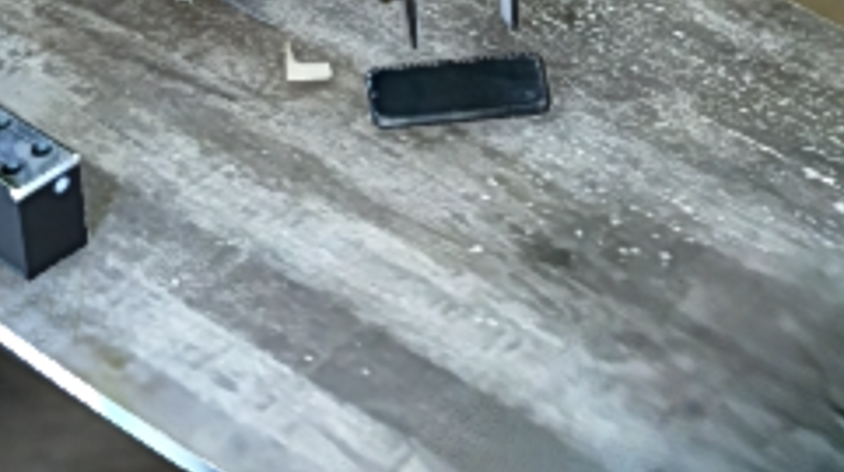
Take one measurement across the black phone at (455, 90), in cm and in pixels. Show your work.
Actual size ~ 15.7 cm
Edges: (368, 99), (549, 82)
Size in pixels = sqrt((549 - 368)**2 + (99 - 82)**2) = 182 px
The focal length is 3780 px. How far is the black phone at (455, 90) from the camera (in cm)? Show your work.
Distance from the camera = focal length * actual size / size in pixels = 3780 * 15.7 / 182 = 326.1 cm
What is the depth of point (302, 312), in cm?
306.8
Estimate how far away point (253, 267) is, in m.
3.118
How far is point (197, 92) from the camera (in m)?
3.311
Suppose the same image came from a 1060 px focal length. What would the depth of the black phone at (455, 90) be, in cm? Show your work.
Distance from the camera = focal length * actual size / size in pixels = 1060 * 15.7 / 182 = 91.4 cm
